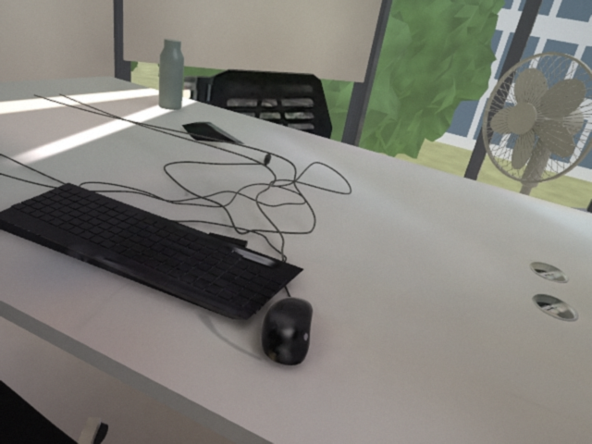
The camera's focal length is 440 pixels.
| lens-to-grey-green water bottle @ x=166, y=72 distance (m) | 1.30 |
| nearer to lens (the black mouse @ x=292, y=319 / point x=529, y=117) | black mouse @ x=292, y=319 |
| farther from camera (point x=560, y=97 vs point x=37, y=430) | point x=560, y=97 |
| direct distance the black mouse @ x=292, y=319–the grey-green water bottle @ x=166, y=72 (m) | 1.04 |
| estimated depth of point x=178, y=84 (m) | 1.33 |
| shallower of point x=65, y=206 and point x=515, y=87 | point x=65, y=206 |
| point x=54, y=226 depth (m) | 0.63 |
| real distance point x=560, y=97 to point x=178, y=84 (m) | 1.25 |
